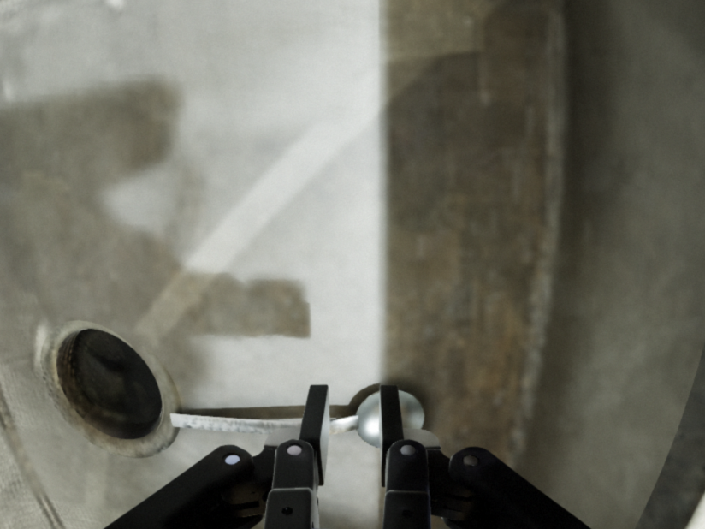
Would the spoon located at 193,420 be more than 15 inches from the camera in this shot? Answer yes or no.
no

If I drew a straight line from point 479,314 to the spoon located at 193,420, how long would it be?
7.2 inches

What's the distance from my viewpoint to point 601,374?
6.5 inches

